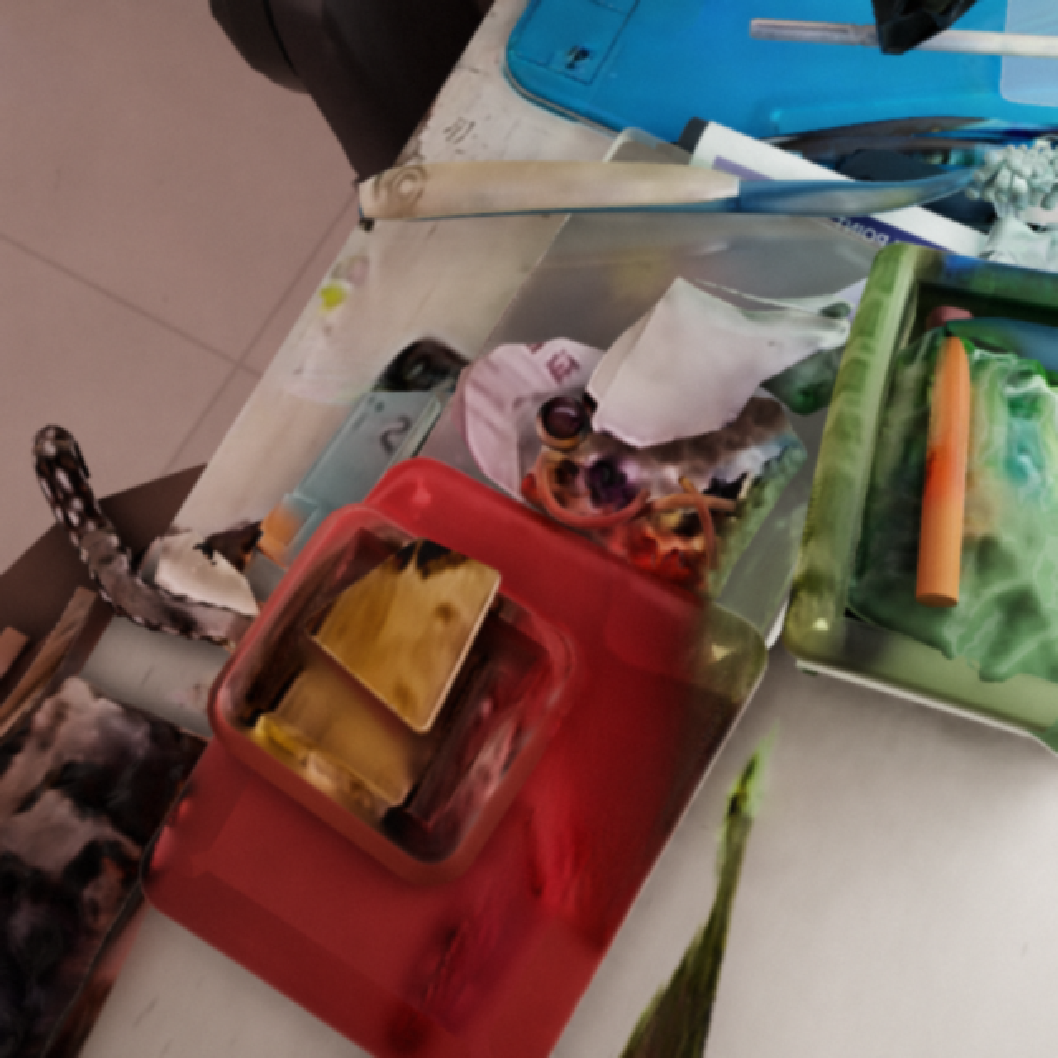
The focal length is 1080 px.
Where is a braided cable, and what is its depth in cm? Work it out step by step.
Pixel: (86, 516)
Opposite edges: (33, 464), (217, 646)
Apparent span = √((217 - 33)² + (646 - 464)²) = 259 px
Real span ≈ 7.1 cm
Depth = focal length × real span / apparent span = 1080 × 7.1 / 259 = 29.6 cm
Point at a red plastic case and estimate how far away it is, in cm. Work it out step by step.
Pixel: (465, 881)
Opposite edges: (303, 1009), (571, 530)
Apparent span = √((571 - 303)² + (1009 - 530)²) = 549 px
Real span ≈ 12.0 cm
Depth = focal length × real span / apparent span = 1080 × 12.0 / 549 = 23.6 cm
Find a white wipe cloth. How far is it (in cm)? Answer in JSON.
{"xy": [710, 338], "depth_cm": 26.7}
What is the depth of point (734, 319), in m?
0.271
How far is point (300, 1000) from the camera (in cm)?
23.3
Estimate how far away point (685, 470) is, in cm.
26.4
